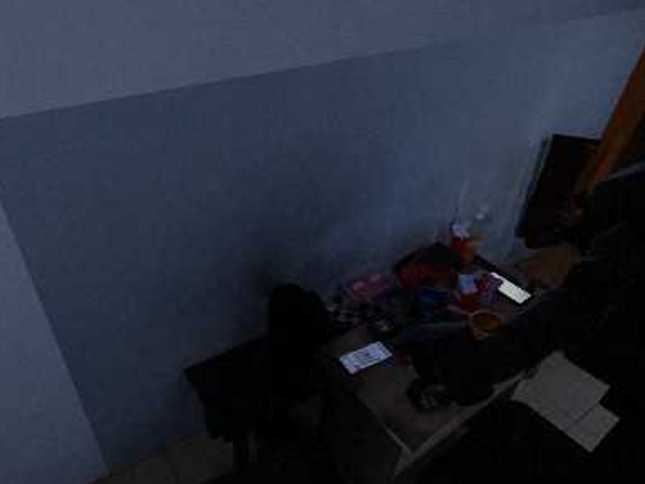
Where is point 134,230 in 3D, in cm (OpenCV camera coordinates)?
(-51.4, -3.0, 124.2)

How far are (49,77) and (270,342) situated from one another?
3.196ft

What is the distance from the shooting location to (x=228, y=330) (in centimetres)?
169.2

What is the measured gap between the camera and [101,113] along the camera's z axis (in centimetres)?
104.2

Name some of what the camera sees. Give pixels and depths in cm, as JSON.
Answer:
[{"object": "pink tissue pack", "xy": [382, 290], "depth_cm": 191.4}]

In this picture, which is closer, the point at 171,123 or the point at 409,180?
the point at 171,123

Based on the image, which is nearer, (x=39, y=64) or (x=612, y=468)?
(x=39, y=64)

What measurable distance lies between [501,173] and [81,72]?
185.7 centimetres

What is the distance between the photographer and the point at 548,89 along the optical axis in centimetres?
214.7

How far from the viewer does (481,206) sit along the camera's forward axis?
2342 mm

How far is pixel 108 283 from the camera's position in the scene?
1.272 metres

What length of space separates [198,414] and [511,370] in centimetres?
143.5

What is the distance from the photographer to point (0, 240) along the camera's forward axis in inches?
40.67

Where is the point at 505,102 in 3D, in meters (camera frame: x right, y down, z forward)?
(0.707, -0.541, 2.003)

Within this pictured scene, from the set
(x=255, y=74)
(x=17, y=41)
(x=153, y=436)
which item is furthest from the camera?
(x=153, y=436)

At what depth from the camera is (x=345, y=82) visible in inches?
56.81

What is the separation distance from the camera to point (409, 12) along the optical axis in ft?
4.785

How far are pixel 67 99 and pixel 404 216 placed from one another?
135.3 centimetres
